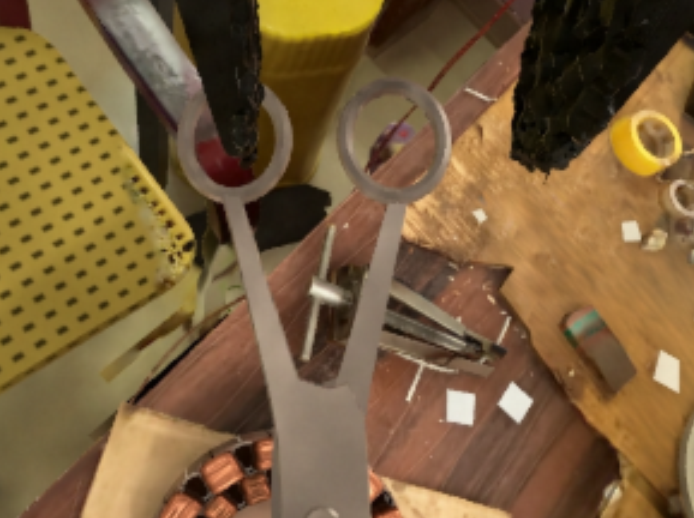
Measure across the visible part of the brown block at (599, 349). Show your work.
Real size: about 6.4 cm
Endpoints: (571, 311), (626, 385)
Size in pixels = sqrt((626 - 571)^2 + (385 - 311)^2) = 92 px
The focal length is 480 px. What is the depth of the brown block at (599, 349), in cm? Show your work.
Depth = focal length * real size / size in pixels = 480 * 6.4 / 92 = 33.4 cm
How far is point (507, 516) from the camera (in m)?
0.301
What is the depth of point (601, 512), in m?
0.318
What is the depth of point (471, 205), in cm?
33.9
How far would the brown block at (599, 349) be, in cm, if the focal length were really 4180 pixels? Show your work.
Depth = focal length * real size / size in pixels = 4180 * 6.4 / 92 = 290.8 cm
